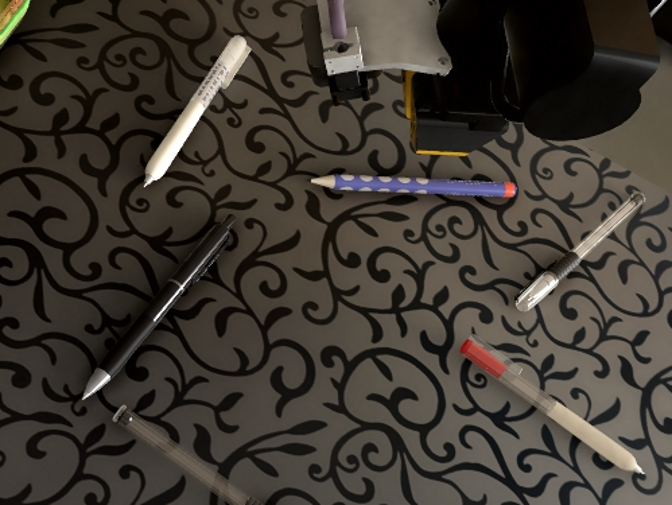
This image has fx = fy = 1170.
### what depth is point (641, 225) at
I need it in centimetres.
approximately 85 centimeters

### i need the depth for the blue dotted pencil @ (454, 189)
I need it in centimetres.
approximately 80 centimeters

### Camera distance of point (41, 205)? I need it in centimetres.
approximately 70 centimeters

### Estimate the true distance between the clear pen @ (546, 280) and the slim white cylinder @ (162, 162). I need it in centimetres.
approximately 27 centimeters

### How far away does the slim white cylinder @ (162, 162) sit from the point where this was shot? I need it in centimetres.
approximately 72 centimeters

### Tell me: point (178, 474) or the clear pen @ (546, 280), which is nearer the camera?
point (178, 474)

